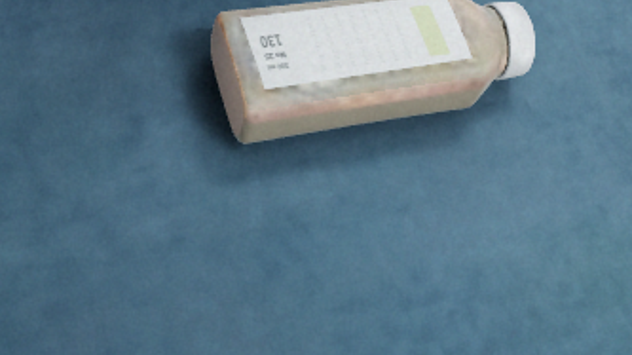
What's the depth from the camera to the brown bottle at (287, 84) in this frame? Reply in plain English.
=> Roughly 19.2 in from the viewpoint.
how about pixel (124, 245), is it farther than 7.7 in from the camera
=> Yes.
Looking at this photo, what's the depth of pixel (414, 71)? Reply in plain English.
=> About 20.0 in from the camera.
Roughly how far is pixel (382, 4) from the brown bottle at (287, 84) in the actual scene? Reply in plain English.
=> Looks like 2.9 in.
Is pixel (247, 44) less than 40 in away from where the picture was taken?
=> Yes.
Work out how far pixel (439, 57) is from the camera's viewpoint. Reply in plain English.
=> It's roughly 20.2 in from the lens.
